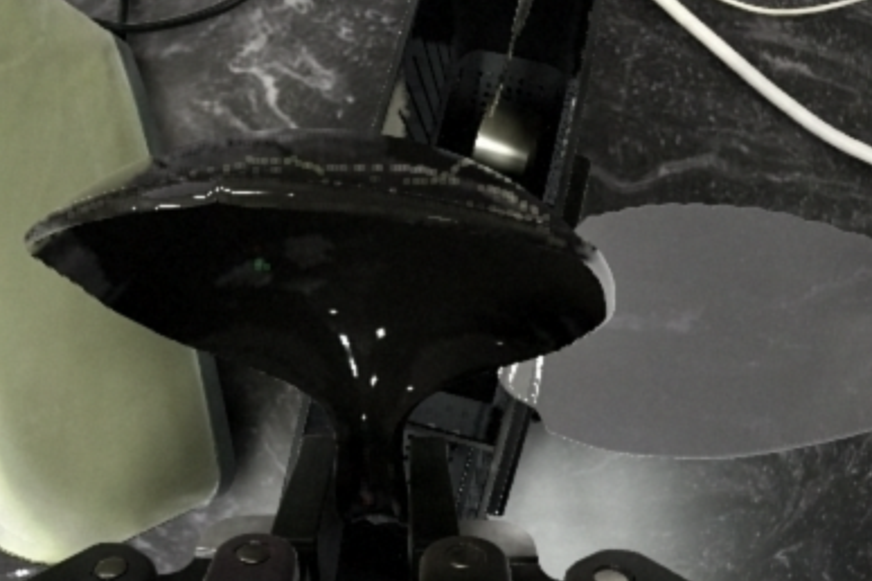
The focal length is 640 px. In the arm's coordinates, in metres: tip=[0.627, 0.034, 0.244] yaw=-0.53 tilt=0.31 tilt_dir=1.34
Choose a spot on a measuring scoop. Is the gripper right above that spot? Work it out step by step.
Measuring scoop: pixel (501, 122)
Where the gripper would land: (430, 399)
Error right in the image ≈ 0.032 m
Error up in the image ≈ 0.112 m
Image right, in the arm's axes = (cos(yaw), sin(yaw)) = (cos(-0.53), sin(-0.53)) = (0.863, -0.506)
Image up, in the arm's axes = (-sin(yaw), cos(yaw)) = (0.506, 0.863)
Move = error right · image right + error up · image up = 0.032 · (0.863, -0.506) + 0.112 · (0.506, 0.863) = (0.084, 0.080) m
Target = tip + move = (0.627, 0.034) + (0.084, 0.080) = (0.711, 0.114) m
Distance to move = √(0.084² + 0.080²) = 0.116 m
Lined up (within 0.02 m)? 0.116 ≥ 0.02, so no
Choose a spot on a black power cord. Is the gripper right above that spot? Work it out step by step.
Black power cord: pixel (109, 25)
Where the gripper would land: (430, 399)
Error right in the image ≈ -0.174 m
Error up in the image ≈ 0.197 m
Image right, in the arm's axes = (cos(yaw), sin(yaw)) = (cos(-0.53), sin(-0.53)) = (0.863, -0.506)
Image up, in the arm's axes = (-sin(yaw), cos(yaw)) = (0.506, 0.863)
Move = error right · image right + error up · image up = -0.174 · (0.863, -0.506) + 0.197 · (0.506, 0.863) = (-0.050, 0.258) m
Target = tip + move = (0.627, 0.034) + (-0.050, 0.258) = (0.577, 0.292) m
Distance to move = √((-0.050)² + 0.258²) = 0.263 m
Lined up (within 0.02 m)? 0.263 ≥ 0.02, so no
